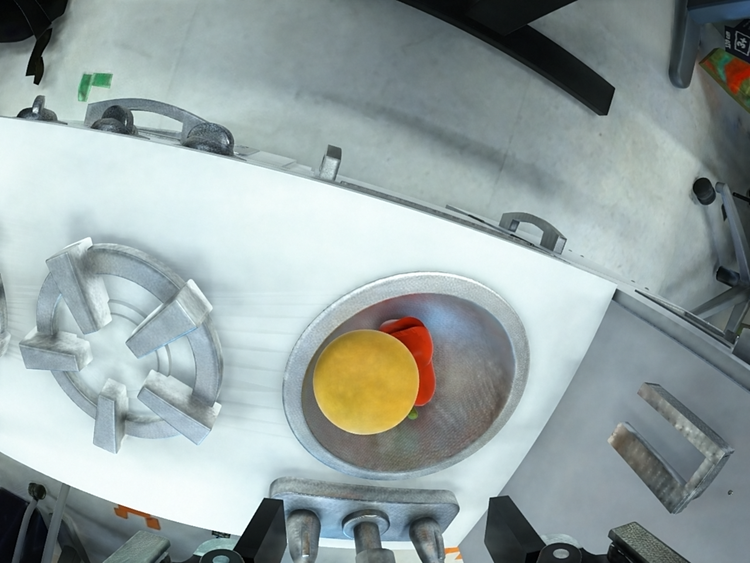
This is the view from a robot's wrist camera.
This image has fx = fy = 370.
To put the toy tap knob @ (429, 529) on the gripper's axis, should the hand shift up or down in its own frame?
In gripper coordinates, pointing straight at the toy tap knob @ (429, 529) requires the gripper to move down.

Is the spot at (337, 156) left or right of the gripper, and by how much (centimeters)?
4 centimeters to the left, approximately.

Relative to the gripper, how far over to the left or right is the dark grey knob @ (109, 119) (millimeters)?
176 millimeters to the left, approximately.

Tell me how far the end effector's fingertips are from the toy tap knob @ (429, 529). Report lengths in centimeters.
The toy tap knob @ (429, 529) is 17 centimeters away.

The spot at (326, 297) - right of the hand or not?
No.

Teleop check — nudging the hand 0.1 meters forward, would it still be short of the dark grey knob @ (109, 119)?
No.

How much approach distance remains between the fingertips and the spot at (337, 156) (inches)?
7 inches from the fingertips.

